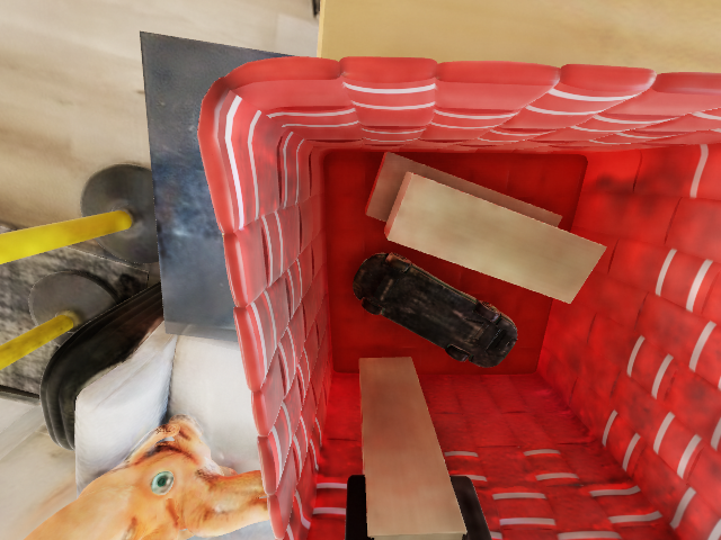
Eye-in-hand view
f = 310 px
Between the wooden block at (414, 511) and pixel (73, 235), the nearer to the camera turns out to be the wooden block at (414, 511).
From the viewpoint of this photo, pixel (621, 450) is 11.6cm away.
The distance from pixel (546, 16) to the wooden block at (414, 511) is 17.1cm.
